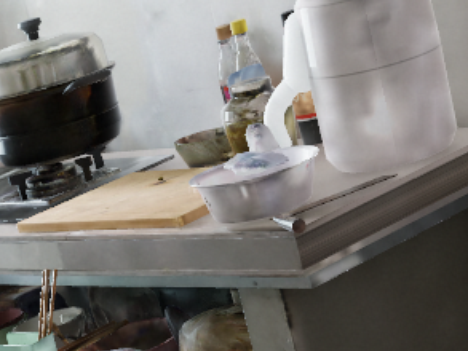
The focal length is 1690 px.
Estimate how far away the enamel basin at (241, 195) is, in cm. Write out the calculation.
Actual span ≈ 19.9 cm
Opposite edges: (199, 196), (314, 173)
Apparent span = √((314 − 199)² + (196 − 173)²) = 117 px
Distance = focal length × actual span ÷ apparent span = 1690 × 19.9 ÷ 117 = 287.4 cm
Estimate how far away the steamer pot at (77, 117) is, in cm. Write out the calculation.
Actual span ≈ 31.0 cm
Opposite edges: (19, 22), (73, 157)
Apparent span = √((73 − 19)² + (157 − 22)²) = 145 px
Distance = focal length × actual span ÷ apparent span = 1690 × 31.0 ÷ 145 = 361.3 cm
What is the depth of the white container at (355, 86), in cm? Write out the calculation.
Actual span ≈ 30.2 cm
Opposite edges: (278, 86), (448, 86)
Apparent span = 448 − 278 = 170 px
Distance = focal length × actual span ÷ apparent span = 1690 × 30.2 ÷ 170 = 300.2 cm
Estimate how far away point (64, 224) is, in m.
3.20
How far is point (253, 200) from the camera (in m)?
2.85
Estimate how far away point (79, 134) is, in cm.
346.1
